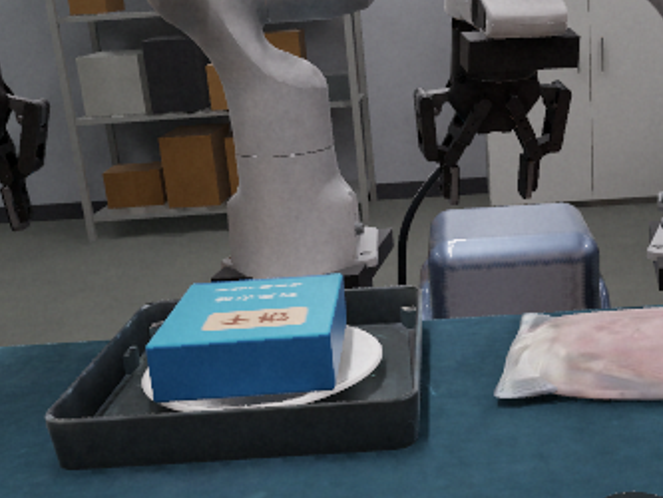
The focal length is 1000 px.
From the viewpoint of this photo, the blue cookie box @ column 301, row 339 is 805mm away.
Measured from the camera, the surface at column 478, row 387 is 846mm away.
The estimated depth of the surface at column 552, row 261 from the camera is 1168mm.
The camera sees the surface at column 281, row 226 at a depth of 1129mm.
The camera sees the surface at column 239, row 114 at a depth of 1118mm.
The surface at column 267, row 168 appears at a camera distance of 1119mm.
